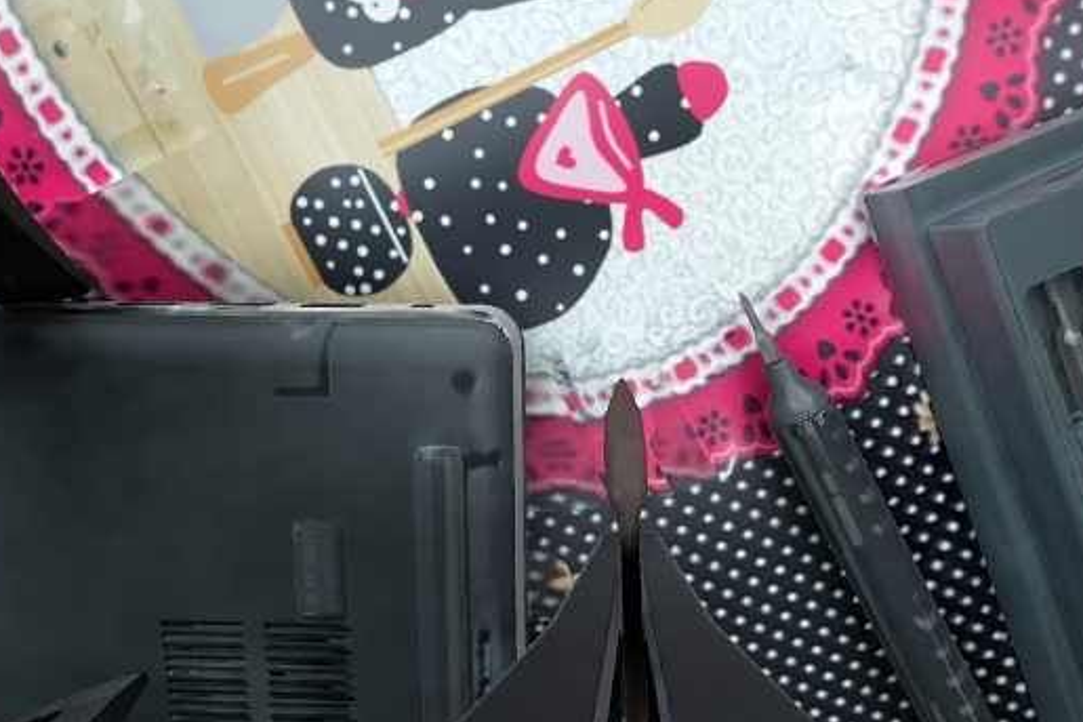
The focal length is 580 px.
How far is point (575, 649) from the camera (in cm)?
6.6
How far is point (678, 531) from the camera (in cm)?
16.1
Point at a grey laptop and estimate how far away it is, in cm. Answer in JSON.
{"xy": [139, 310], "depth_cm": 13.5}
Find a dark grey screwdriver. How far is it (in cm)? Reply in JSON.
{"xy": [856, 525], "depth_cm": 14.2}
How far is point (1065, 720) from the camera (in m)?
0.15
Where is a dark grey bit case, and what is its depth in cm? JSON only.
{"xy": [1077, 720], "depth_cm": 14.3}
